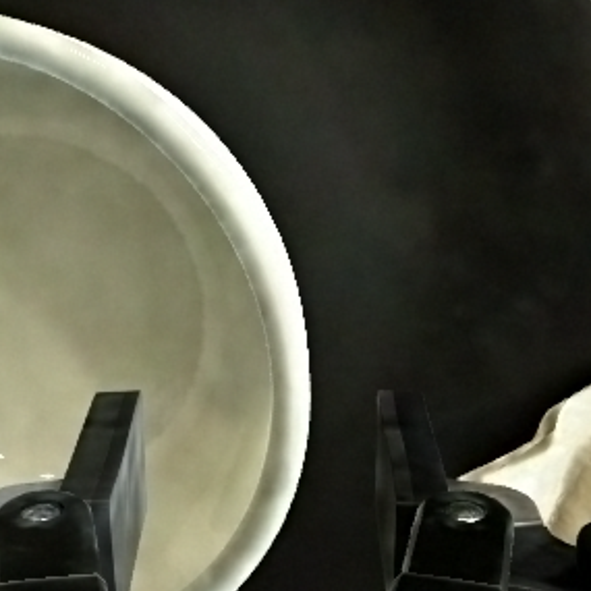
Q: checking depth order, pixel 424,100 or pixel 262,278 nearer the camera?
A: Pixel 262,278
Q: Tell me the distance between the camera and pixel 573,486. Report lengths in mm.
A: 268 mm
Q: Tell me: pixel 208,589 or pixel 34,162, which is nearer the camera?
A: Pixel 208,589
Q: Are the camera and pixel 448,210 separated by more than 600 mm? Return a boolean.
A: False
Q: From the camera, how far is pixel 347,498, in mm?
A: 286 mm
